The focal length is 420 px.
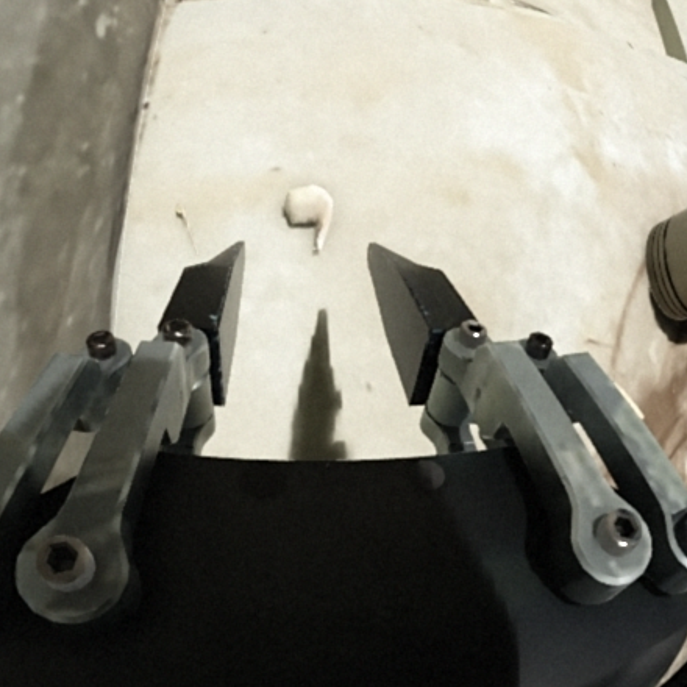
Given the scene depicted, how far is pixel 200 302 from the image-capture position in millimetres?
81

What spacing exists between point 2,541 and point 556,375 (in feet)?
0.251

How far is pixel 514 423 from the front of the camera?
5.4 cm

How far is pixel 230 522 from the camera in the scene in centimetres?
4.2

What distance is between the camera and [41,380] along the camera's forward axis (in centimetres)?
4.5

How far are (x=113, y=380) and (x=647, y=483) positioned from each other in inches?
3.04

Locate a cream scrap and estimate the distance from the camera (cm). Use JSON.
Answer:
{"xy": [299, 205], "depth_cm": 17.0}

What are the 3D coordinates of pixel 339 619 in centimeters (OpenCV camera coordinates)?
(0.1, 2.6, 3.5)

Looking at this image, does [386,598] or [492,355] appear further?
[492,355]

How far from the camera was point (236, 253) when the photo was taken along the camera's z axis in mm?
108

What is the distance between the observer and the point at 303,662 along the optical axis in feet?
0.100

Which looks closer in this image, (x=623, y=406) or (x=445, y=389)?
(x=623, y=406)

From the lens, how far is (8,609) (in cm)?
2.6

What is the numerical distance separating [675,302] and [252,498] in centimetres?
25.4

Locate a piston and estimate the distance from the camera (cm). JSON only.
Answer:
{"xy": [675, 283], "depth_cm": 18.5}

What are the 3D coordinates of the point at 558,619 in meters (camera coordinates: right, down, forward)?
(0.024, 0.030, 0.034)

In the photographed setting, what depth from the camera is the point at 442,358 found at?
0.250 ft

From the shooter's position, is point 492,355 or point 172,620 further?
point 492,355
